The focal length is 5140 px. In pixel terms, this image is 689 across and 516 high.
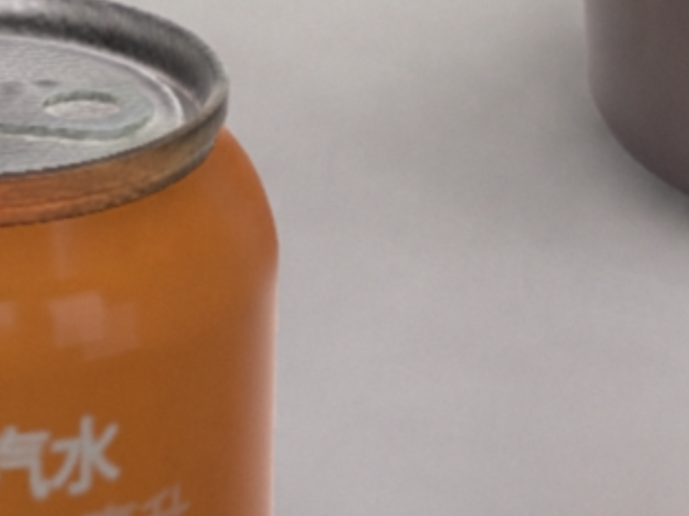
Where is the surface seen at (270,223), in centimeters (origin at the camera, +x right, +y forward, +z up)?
(-0.7, 52.0, 0.3)

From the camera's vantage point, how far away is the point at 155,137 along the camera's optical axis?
512mm

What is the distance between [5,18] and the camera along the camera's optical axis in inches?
21.26

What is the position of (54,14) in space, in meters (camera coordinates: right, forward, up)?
(-0.030, 0.539, 0.026)

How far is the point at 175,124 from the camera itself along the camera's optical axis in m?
0.52

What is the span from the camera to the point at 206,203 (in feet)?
1.67

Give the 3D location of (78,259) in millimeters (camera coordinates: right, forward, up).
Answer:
(-26, 496, 0)

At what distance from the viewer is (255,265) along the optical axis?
0.51m

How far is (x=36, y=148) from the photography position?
50.8cm

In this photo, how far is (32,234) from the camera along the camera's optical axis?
49.5cm

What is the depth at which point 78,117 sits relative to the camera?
1.694 ft

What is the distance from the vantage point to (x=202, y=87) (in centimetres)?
52.3

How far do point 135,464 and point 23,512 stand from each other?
0.01m
